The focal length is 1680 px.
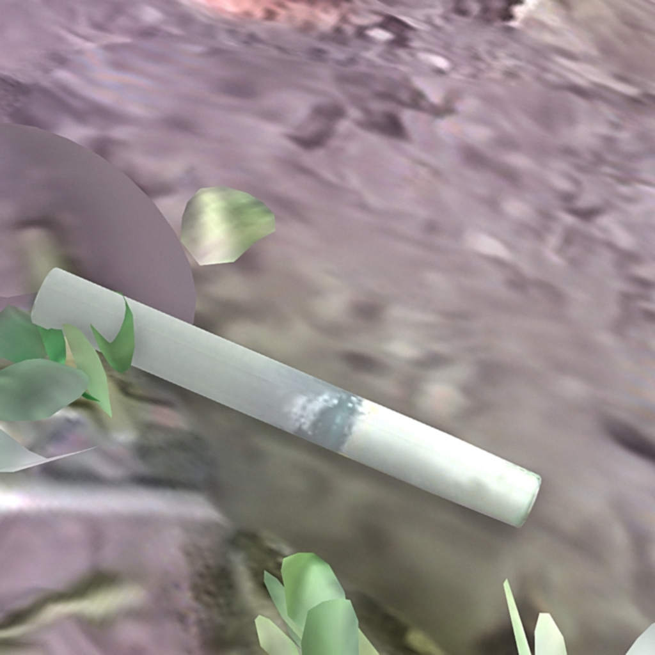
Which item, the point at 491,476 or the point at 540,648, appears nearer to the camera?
the point at 540,648

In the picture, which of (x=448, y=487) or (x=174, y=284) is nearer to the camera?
(x=448, y=487)

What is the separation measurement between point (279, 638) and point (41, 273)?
7.19 inches

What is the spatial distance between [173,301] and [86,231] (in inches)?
1.37

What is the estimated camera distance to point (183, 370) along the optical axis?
0.406m

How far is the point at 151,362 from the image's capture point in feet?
1.335

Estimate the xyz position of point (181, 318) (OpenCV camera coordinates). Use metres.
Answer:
(-0.037, -0.002, 0.430)

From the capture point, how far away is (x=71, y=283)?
408 millimetres

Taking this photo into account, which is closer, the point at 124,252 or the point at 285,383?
the point at 285,383

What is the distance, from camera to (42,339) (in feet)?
1.359

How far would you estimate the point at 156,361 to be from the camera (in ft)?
1.334

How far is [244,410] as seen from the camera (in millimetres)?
409

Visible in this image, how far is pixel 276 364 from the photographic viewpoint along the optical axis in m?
0.409

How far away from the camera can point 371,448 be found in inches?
15.92

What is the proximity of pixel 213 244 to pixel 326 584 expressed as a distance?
0.074 metres

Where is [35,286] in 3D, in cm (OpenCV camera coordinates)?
(-7.4, -1.0, 42.8)

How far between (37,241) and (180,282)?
0.041 m
